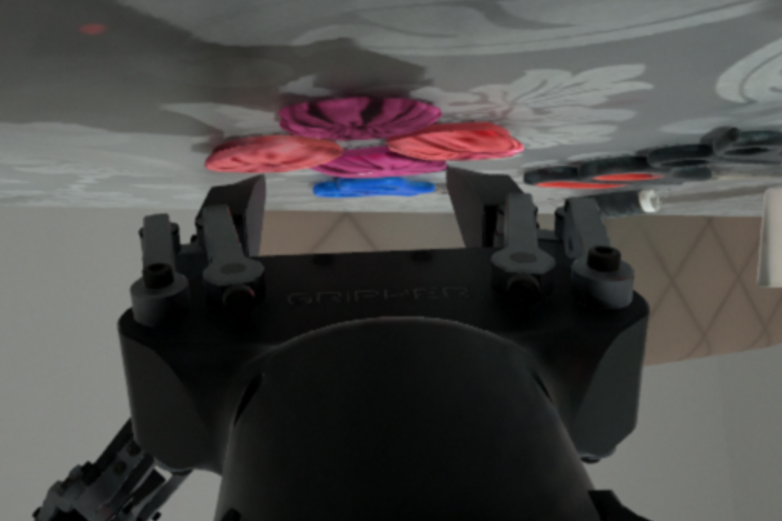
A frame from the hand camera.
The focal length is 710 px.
**Question:** wrist view, how much up or down to line the jaws with the dark grey thread spool, in meters? Leave out the unit. Count up as positive.
**Answer:** -0.098

**Question:** wrist view, how much up or down to line the jaws with the coral rosette at (441,142), in meters? Leave out the unit. Use signs: + is up.
**Answer:** 0.008

**Question:** wrist view, how much up or down to line the jaws with the surface at (472,145), in meters? Leave out the unit. Positive means up.
**Answer:** 0.007

**Question:** wrist view, how much up or down to line the jaws with the surface at (265,139), in meters? Leave out the unit. Count up as positive.
**Answer:** 0.008

